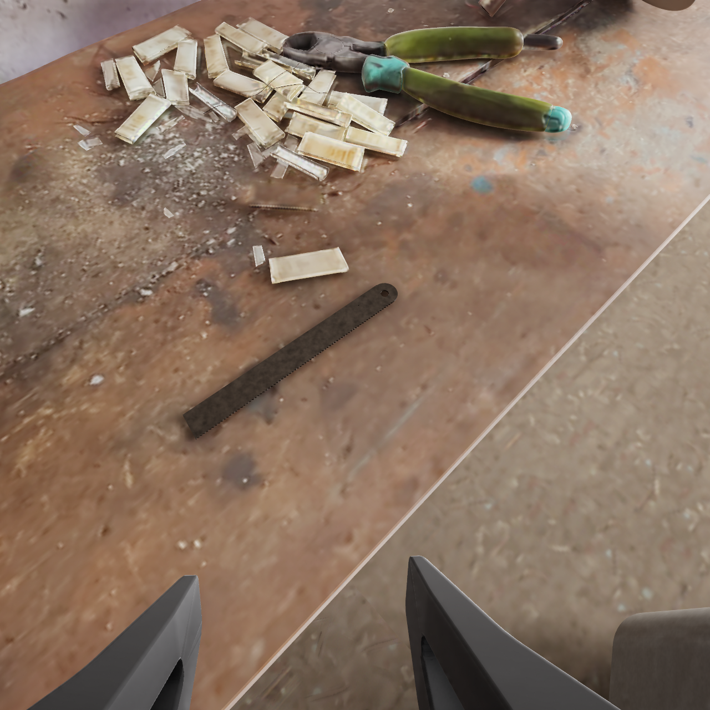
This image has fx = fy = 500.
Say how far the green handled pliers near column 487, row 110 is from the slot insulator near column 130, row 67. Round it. Approximately 22cm
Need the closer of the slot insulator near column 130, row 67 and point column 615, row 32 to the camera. The slot insulator near column 130, row 67
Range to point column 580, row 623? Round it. Approximately 64cm
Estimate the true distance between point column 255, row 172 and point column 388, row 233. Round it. Approximately 8cm
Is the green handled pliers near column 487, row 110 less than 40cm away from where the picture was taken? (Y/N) Y
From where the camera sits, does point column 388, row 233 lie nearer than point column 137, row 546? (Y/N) N
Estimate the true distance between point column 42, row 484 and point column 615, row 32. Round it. Approximately 46cm
